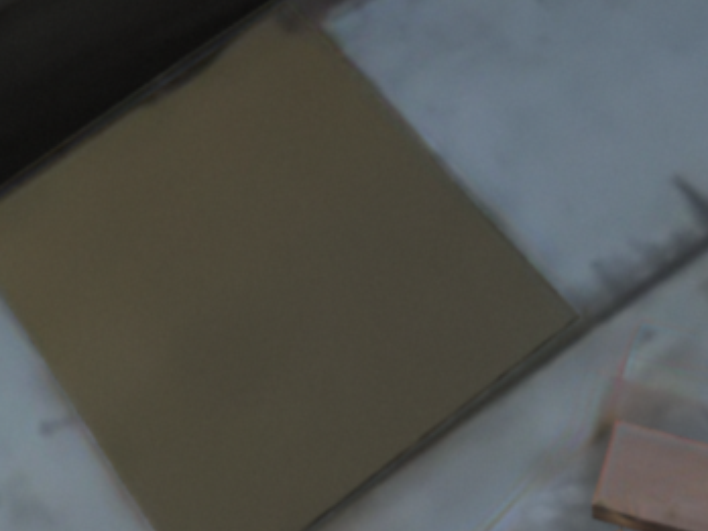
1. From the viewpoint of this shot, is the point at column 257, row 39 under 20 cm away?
No
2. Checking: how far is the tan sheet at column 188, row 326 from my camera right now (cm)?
40.7 cm
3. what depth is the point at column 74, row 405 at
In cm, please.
40.3 cm
